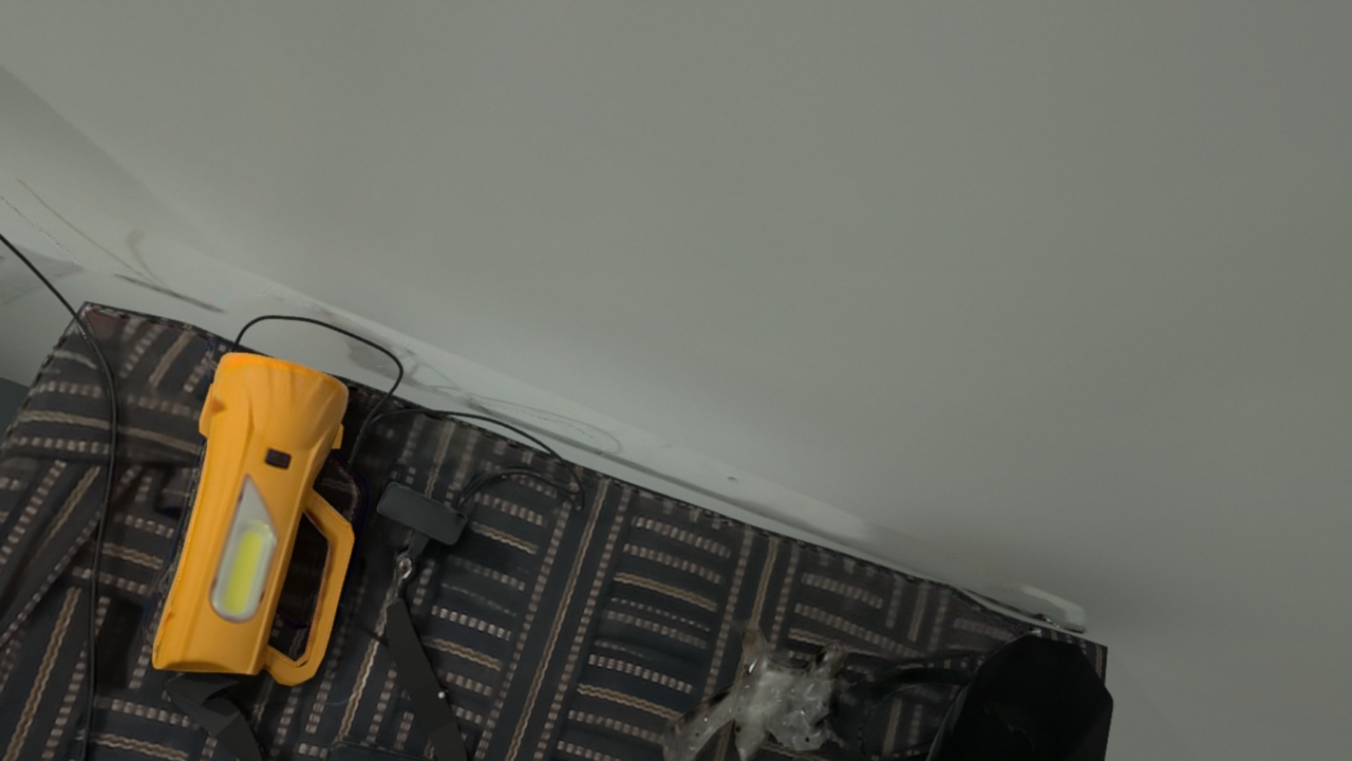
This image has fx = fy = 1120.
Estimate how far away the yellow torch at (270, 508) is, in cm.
78.6
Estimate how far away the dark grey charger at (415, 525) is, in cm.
86.7
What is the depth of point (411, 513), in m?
0.869
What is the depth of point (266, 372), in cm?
80.2
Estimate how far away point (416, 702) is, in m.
0.869
